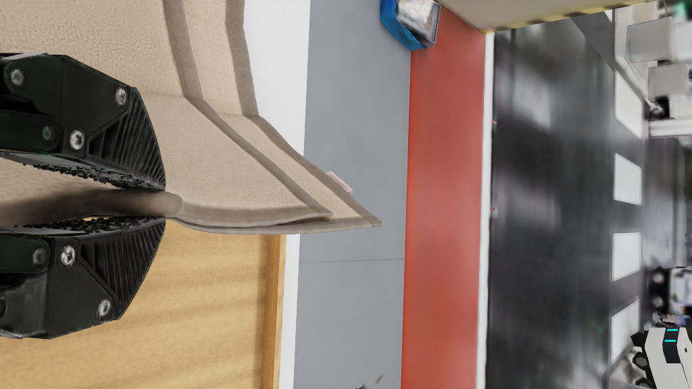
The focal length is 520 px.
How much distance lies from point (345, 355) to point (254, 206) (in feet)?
5.691

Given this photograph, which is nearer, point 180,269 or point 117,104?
point 117,104

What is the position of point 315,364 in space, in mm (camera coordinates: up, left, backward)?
(-586, 104, -1777)

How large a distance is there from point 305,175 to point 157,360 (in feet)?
0.628

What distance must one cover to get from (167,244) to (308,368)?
1442 millimetres

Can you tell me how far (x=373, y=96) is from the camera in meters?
2.052

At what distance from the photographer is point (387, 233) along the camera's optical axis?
7.005ft

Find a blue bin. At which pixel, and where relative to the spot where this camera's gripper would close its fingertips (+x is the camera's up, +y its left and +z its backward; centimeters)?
(392, 20), offset (69.8, -26.1, -185.3)

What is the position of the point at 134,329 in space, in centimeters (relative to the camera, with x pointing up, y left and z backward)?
(-10.3, 16.1, -39.3)

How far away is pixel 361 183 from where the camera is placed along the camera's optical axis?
198.7 cm

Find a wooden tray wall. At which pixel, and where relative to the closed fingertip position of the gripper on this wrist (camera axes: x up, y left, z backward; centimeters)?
[272, 325], offset (-12.1, -0.6, -28.8)

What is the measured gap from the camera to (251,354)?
48.5 centimetres

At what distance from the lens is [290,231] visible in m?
0.288

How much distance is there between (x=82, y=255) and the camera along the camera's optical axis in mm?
141

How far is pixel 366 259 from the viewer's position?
2.016 m

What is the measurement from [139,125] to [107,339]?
26.7cm

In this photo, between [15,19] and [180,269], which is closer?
[15,19]

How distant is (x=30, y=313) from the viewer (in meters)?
0.117

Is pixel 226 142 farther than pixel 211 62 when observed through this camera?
No
